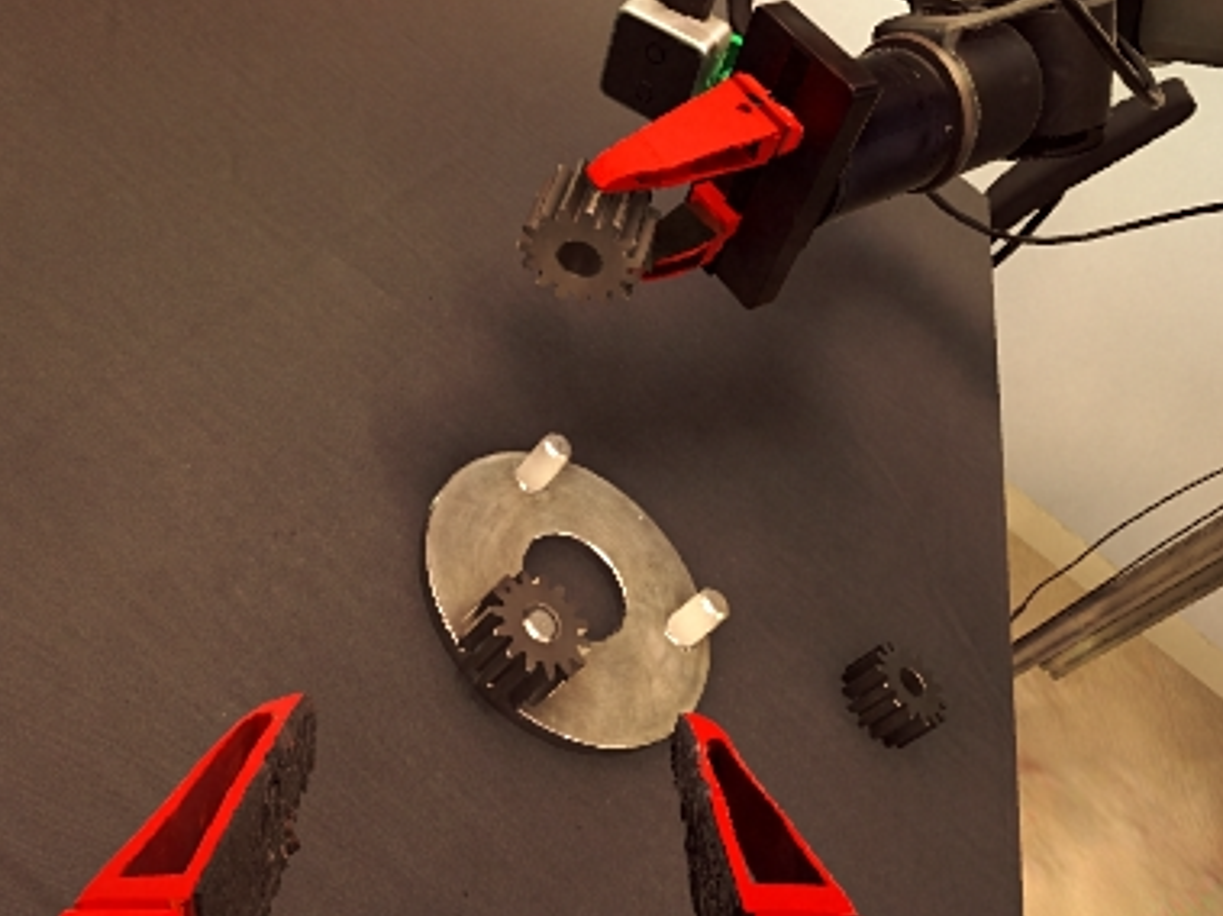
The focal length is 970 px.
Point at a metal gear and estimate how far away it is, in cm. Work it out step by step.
Pixel: (621, 224)
Endpoints: (532, 208), (645, 264)
Size in pixels = √((645 − 532)² + (264 − 208)²) = 126 px
Actual size ≈ 4.1 cm
Depth = focal length × actual size / size in pixels = 970 × 4.1 / 126 = 31.6 cm
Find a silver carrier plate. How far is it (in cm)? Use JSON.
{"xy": [637, 672], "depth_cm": 39.2}
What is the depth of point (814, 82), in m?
0.314
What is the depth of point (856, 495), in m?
0.589
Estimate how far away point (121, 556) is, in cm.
31.9
